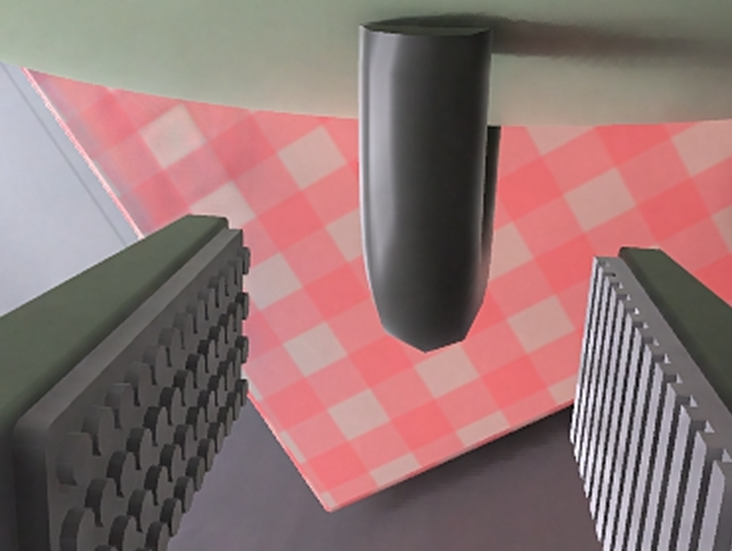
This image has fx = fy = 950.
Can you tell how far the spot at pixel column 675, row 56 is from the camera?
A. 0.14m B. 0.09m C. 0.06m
A.
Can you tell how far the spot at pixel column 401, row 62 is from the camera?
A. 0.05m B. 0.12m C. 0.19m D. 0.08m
B.
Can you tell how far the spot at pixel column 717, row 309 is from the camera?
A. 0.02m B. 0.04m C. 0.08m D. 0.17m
C.
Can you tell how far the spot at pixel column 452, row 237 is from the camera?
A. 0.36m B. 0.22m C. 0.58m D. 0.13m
D.
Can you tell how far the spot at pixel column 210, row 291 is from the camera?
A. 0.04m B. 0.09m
B.
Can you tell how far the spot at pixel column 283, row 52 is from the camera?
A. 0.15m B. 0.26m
A.
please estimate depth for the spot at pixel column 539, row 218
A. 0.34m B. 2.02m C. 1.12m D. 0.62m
D.
